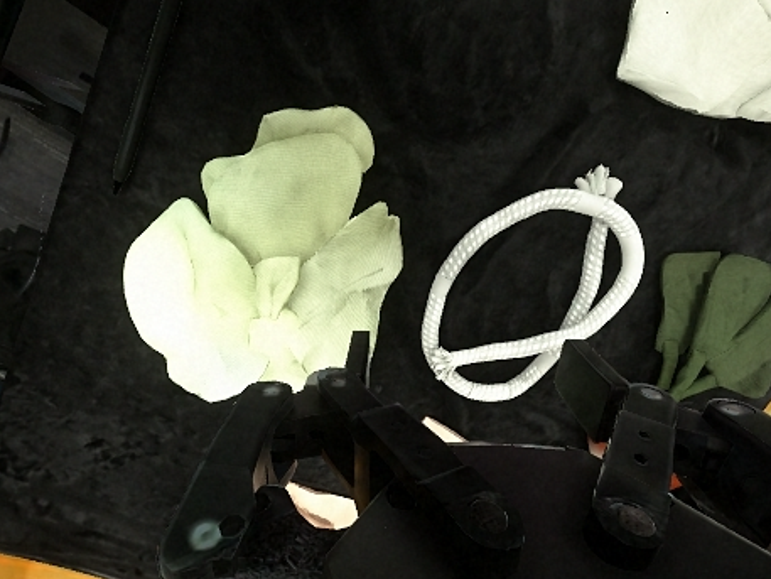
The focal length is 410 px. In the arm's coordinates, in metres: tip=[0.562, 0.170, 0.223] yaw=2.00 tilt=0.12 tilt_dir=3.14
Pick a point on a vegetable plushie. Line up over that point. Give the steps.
Vegetable plushie: pixel (717, 314)
Spot straight below the gripper: (417, 284)
Gap right in the image ≈ 0.219 m
Gap up in the image ≈ -0.017 m
Image right, in the arm's axes = (cos(yaw), sin(yaw)) = (cos(2.00), sin(2.00)) = (-0.416, 0.909)
Image up, in the arm's axes = (-sin(yaw), cos(yaw)) = (-0.909, -0.416)
Move = gap right * image right + gap up * image up = 0.219 * (-0.416, 0.909) + (-0.017) * (-0.909, -0.416) = (-0.076, 0.206) m
Goal = tip + move = (0.562, 0.170) + (-0.076, 0.206) = (0.486, 0.376) m
Distance to move = sqrt((-0.076)^2 + 0.206^2) = 0.220 m
Already lined up (within 0.02 m)? 0.220 >= 0.02, so no
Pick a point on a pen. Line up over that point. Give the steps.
Pen: pixel (134, 124)
Spot straight below the gripper: (417, 284)
Gap right in the image ≈ -0.194 m
Gap up in the image ≈ 0.107 m
Image right, in the arm's axes = (cos(yaw), sin(yaw)) = (cos(2.00), sin(2.00)) = (-0.416, 0.909)
Image up, in the arm's axes = (-sin(yaw), cos(yaw)) = (-0.909, -0.416)
Move = gap right * image right + gap up * image up = -0.194 * (-0.416, 0.909) + 0.107 * (-0.909, -0.416) = (-0.017, -0.221) m
Goal = tip + move = (0.562, 0.170) + (-0.017, -0.221) = (0.545, -0.051) m
Distance to move = sqrt((-0.017)^2 + (-0.221)^2) = 0.222 m
Already lined up (within 0.02 m)? 0.222 >= 0.02, so no
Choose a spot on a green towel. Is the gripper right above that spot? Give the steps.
Green towel: pixel (292, 318)
Spot straight below the gripper: (417, 284)
Gap right in the image ≈ -0.089 m
Gap up in the image ≈ -0.016 m
Image right, in the arm's axes = (cos(yaw), sin(yaw)) = (cos(2.00), sin(2.00)) = (-0.416, 0.909)
Image up, in the arm's axes = (-sin(yaw), cos(yaw)) = (-0.909, -0.416)
Move = gap right * image right + gap up * image up = -0.089 * (-0.416, 0.909) + (-0.016) * (-0.909, -0.416) = (0.052, -0.074) m
Goal = tip + move = (0.562, 0.170) + (0.052, -0.074) = (0.614, 0.096) m
Distance to move = sqrt(0.052^2 + (-0.074)^2) = 0.090 m
Lined up (within 0.02 m)? 0.090 >= 0.02, so no
